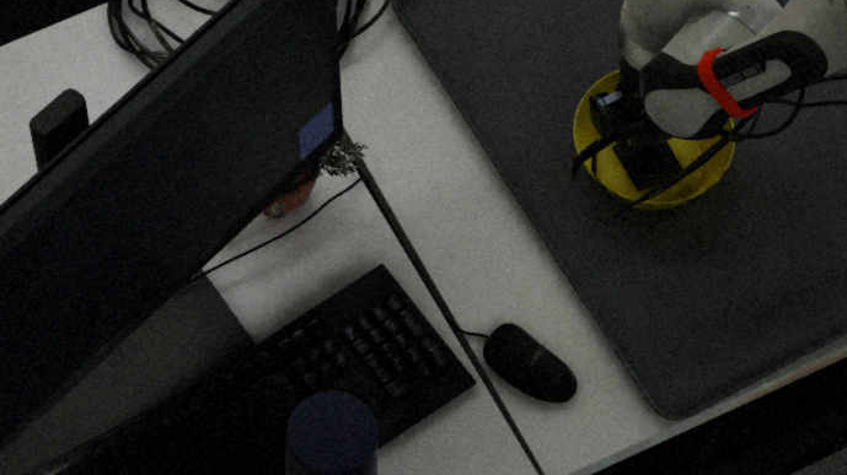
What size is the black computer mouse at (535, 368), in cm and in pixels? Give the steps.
Physical span ≈ 10.9 cm
Edges: (488, 337), (573, 394)
Apparent span = √((573 − 488)² + (394 − 337)²) = 102 px
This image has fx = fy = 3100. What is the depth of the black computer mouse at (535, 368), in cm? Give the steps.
Distance from the camera = focal length × physical span / apparent span = 3100 × 10.9 / 102 = 331.3 cm
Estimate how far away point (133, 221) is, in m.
3.007
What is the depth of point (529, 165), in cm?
343.2
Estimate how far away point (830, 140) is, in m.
3.465
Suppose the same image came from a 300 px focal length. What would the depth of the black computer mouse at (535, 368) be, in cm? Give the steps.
Distance from the camera = focal length × physical span / apparent span = 300 × 10.9 / 102 = 32.1 cm
